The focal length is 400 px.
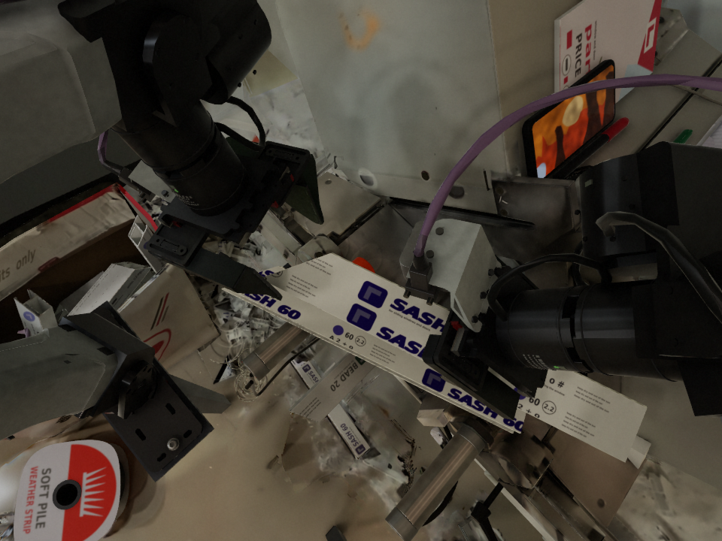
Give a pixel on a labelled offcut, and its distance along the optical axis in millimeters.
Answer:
[353, 369], 662 millimeters

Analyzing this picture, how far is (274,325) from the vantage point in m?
1.412

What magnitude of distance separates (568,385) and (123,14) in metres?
0.434

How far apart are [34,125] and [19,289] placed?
110.9 centimetres

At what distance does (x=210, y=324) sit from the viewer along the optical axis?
4.170ft

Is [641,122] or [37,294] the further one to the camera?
[37,294]

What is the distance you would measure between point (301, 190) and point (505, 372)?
228mm

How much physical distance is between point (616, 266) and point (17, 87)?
30.4 centimetres

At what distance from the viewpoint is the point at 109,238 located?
42.76 inches

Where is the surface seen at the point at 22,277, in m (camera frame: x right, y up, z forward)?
(-0.829, -0.018, 0.918)

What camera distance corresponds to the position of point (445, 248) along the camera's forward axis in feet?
0.930

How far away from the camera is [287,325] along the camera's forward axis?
0.498 m

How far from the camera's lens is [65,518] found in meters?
1.023

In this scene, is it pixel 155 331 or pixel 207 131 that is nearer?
pixel 207 131

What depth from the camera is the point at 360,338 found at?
0.483m

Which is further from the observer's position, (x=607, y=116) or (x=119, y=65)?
(x=607, y=116)

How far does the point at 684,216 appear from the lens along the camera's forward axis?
21.7cm

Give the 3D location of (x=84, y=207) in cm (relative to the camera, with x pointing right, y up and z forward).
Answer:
(-66.7, 15.1, 91.7)
